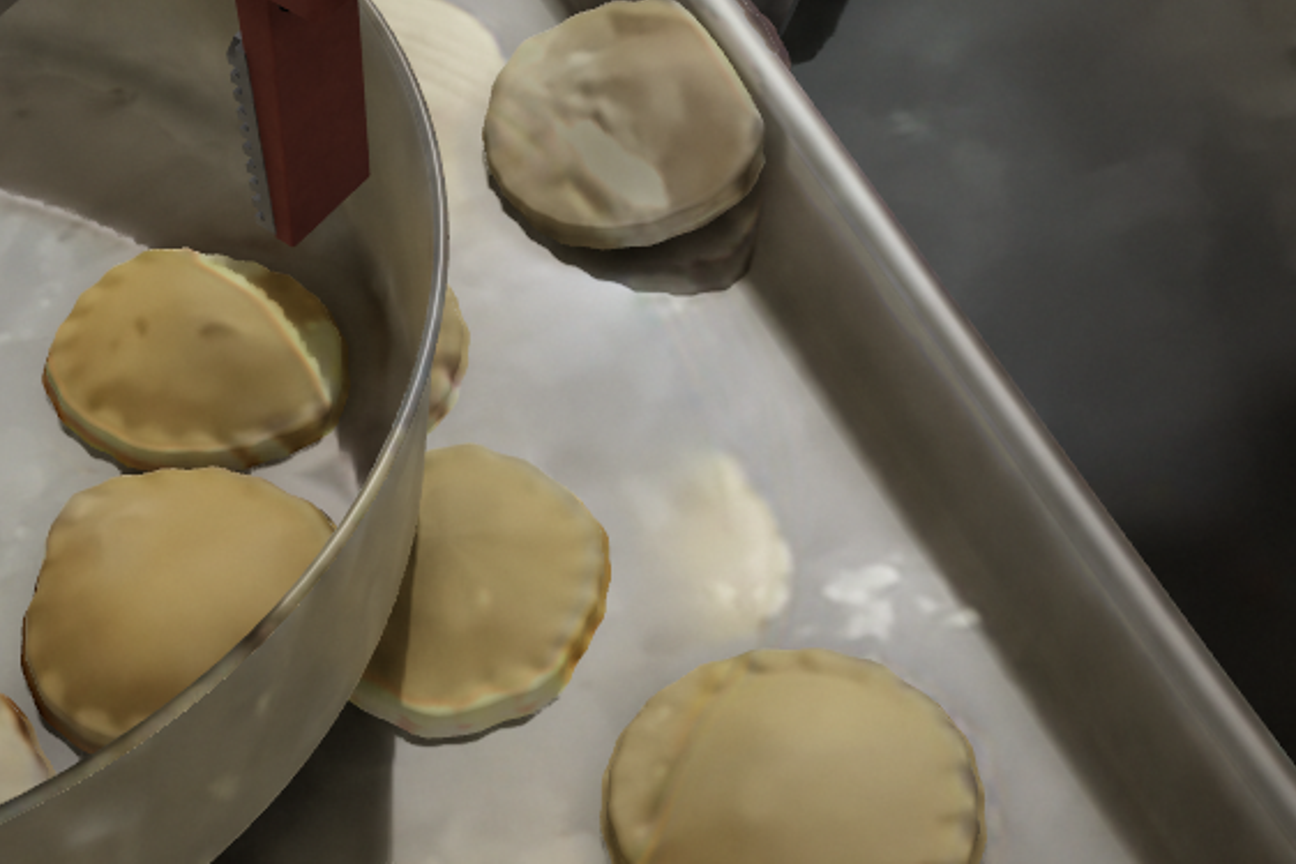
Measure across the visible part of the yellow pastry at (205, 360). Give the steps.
True size ≈ 5.4 cm
Edge pixels: (46, 360), (348, 360)
Size in the image = 348 - 46 = 302 px
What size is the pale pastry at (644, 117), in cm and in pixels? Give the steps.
True size ≈ 4.9 cm
Edge pixels: (500, 189), (735, 72)
Size in the image = sqrt((735 - 500)^2 + (189 - 72)^2) = 263 px
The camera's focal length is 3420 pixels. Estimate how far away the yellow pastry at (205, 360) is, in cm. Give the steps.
Distance from the camera = focal length * true size / size in the image = 3420 * 5.4 / 302 = 61.2 cm
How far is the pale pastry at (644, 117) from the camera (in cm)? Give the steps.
Distance from the camera = focal length * true size / size in the image = 3420 * 4.9 / 263 = 63.7 cm
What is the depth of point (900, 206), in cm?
167.1
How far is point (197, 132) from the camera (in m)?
0.650
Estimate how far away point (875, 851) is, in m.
0.534
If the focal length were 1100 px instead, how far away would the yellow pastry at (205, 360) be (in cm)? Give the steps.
Distance from the camera = focal length * true size / size in the image = 1100 * 5.4 / 302 = 19.7 cm
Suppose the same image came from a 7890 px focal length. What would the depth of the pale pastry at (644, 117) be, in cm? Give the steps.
Distance from the camera = focal length * true size / size in the image = 7890 * 4.9 / 263 = 147.0 cm
